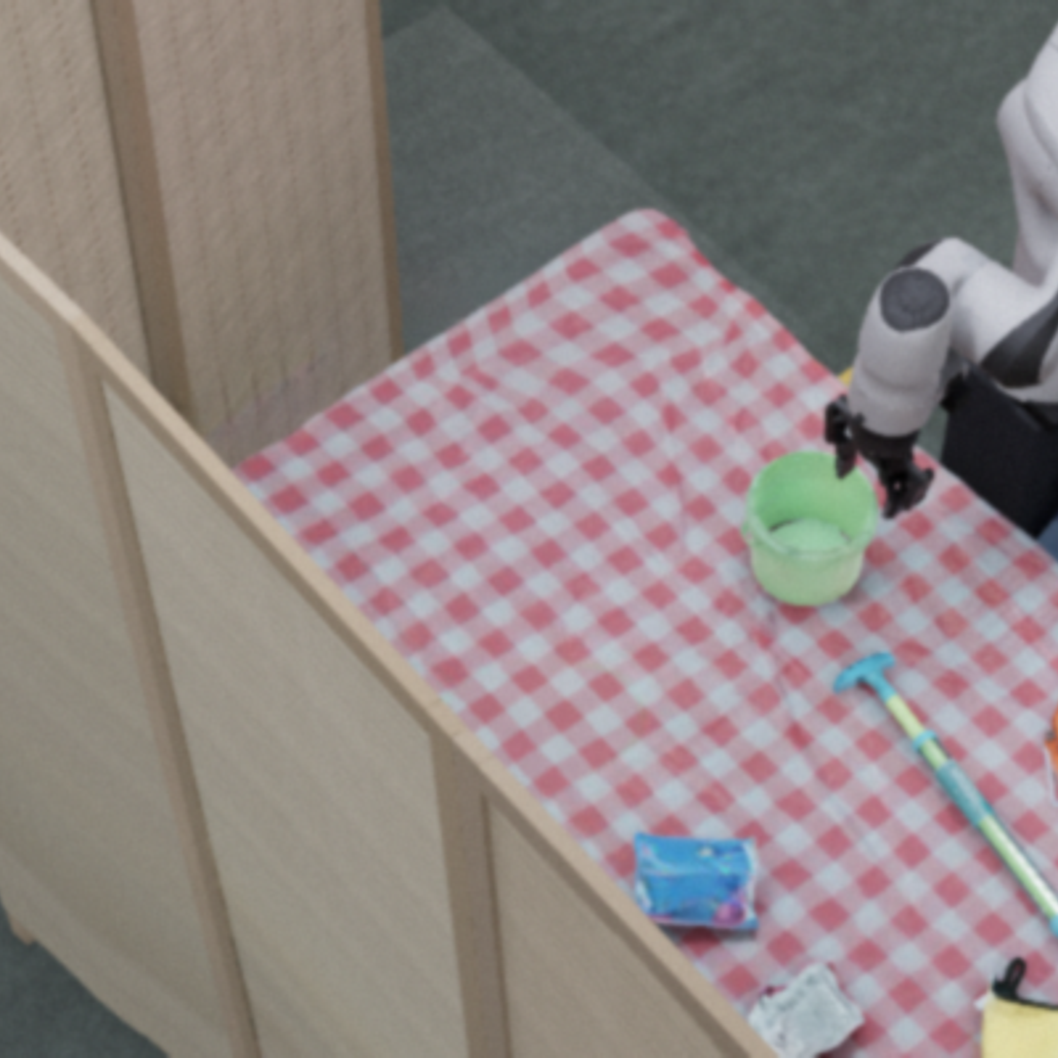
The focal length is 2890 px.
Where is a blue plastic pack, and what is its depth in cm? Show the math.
Position in the image: (683, 897)
Opposite edges: (635, 877), (753, 883)
Apparent size = √((753 - 635)² + (883 - 877)²) = 118 px
True size ≈ 12.4 cm
Depth = focal length · true size / apparent size = 2890 · 12.4 / 118 = 303.7 cm
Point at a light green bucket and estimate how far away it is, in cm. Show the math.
Position in the image: (808, 556)
Opposite edges: (746, 504), (864, 549)
Apparent size = √((864 - 746)² + (549 - 504)²) = 126 px
True size ≈ 13.9 cm
Depth = focal length · true size / apparent size = 2890 · 13.9 / 126 = 318.8 cm
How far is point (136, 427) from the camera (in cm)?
224.5
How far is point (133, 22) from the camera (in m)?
3.10
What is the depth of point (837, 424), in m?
3.05
